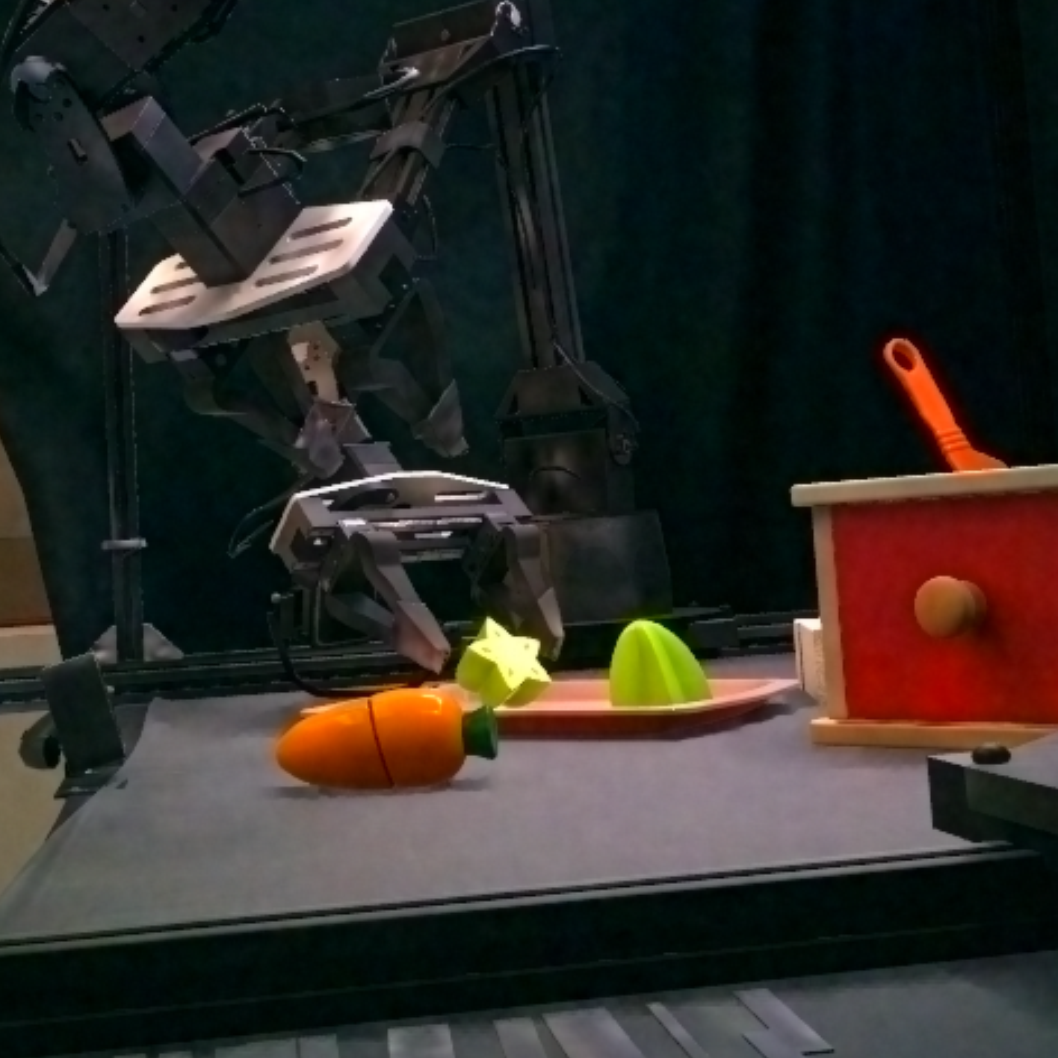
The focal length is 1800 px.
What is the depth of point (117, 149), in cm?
70.8
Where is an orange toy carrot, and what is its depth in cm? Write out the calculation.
Position in the image: (438, 738)
Edges: (378, 737), (497, 737)
Apparent size = 497 - 378 = 119 px
Actual size ≈ 4.5 cm
Depth = focal length × actual size / apparent size = 1800 × 4.5 / 119 = 68.1 cm
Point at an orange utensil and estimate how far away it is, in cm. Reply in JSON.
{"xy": [947, 435], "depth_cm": 101.5}
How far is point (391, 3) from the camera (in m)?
1.46
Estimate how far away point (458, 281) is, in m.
1.53
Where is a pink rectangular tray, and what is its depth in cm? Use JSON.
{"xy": [545, 720], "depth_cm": 81.8}
